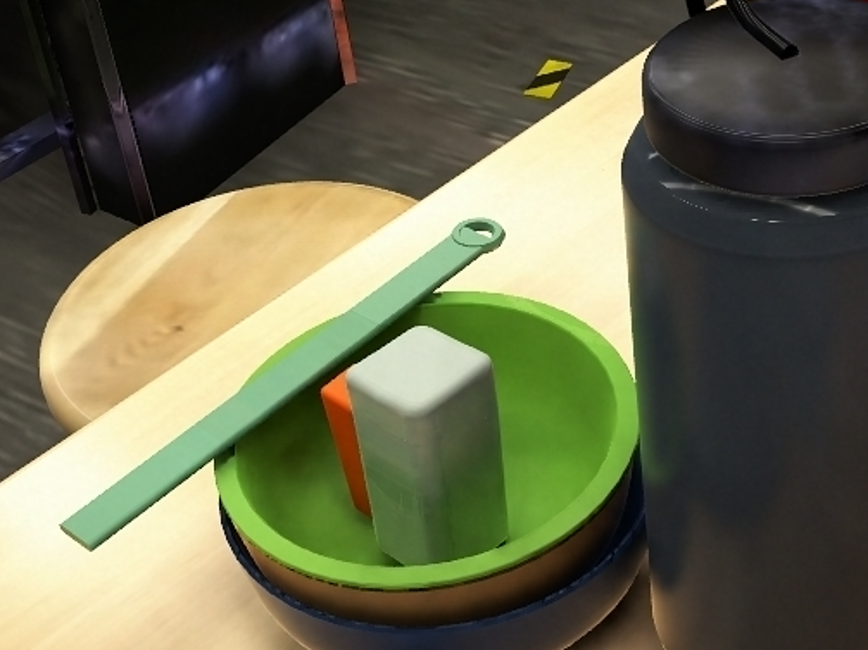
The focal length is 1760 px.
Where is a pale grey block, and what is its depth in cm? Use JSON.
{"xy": [430, 400], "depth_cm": 52.3}
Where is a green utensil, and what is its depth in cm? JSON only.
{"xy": [409, 288], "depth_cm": 63.9}
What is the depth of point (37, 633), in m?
0.62
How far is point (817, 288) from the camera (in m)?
0.44
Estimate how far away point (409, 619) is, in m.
0.55
